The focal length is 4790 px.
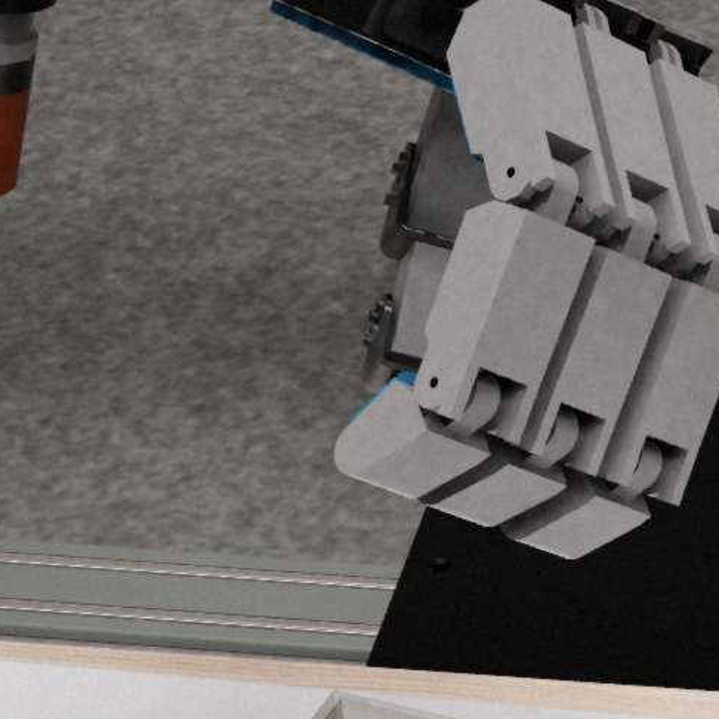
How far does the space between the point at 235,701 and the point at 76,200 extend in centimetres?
149.6

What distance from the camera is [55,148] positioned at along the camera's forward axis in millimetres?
2949

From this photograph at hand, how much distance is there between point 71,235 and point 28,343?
0.115 metres

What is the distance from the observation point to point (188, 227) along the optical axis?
2860mm

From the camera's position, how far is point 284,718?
4.630 ft

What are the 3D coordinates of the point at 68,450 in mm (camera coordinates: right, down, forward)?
(-162, 51, 2676)

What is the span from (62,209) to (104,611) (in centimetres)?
44.0

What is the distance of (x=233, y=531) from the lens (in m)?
2.598

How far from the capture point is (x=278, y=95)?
297.8 centimetres

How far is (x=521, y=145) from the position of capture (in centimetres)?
121.4

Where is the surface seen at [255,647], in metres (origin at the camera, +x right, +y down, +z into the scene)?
(-0.054, 0.149, 2.481)

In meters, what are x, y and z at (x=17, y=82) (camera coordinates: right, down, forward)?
(-0.106, -0.086, 1.487)

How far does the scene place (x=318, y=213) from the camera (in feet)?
9.380

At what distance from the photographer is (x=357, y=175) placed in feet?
9.486

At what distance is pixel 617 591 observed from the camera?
6.267 ft

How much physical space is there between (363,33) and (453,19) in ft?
0.082

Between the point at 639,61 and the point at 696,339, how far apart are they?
76mm

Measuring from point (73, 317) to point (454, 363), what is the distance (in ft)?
5.222
